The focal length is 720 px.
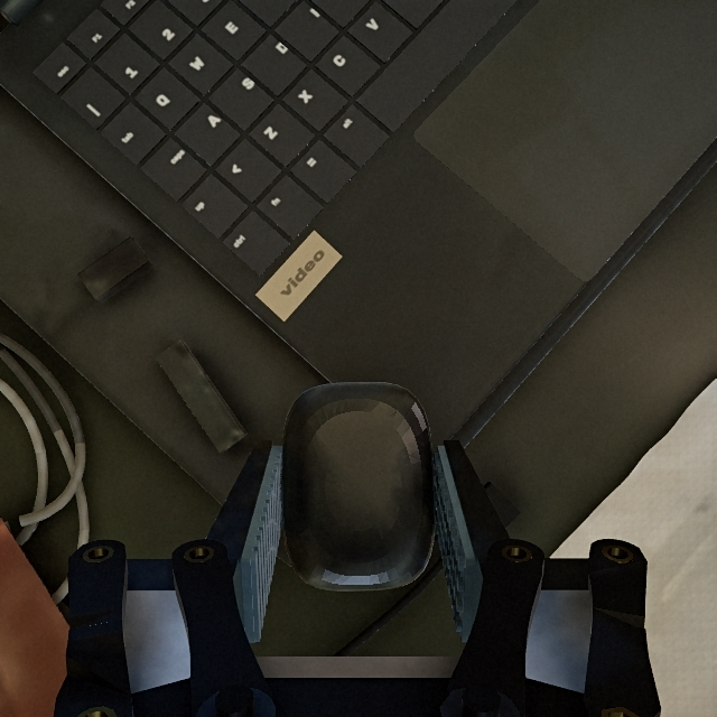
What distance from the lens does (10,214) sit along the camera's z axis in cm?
27.4

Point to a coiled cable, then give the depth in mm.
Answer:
[28, 385], 286 mm

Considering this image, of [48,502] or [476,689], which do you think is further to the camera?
[48,502]

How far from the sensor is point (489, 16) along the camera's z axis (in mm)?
269

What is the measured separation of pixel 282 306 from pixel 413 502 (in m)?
0.091

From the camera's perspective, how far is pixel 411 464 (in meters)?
0.204

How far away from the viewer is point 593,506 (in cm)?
28.3

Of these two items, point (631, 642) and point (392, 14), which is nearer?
point (631, 642)

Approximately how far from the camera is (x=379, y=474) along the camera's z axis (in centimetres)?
20.2

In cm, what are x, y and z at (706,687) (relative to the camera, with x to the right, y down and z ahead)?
(13.2, 12.4, 27.3)

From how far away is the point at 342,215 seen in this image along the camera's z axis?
10.28 inches

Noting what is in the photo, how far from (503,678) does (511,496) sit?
0.176 metres

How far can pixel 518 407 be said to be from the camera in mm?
287

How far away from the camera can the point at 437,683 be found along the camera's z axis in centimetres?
11.6

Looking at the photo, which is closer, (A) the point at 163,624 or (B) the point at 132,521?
(A) the point at 163,624

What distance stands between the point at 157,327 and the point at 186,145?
0.068m

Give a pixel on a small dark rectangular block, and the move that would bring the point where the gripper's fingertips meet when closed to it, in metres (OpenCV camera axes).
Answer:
[204, 402], offset (-0.055, -0.020, 0.043)

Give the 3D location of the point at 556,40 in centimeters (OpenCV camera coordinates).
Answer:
(7.4, -11.8, 26.8)

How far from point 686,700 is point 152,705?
0.236m
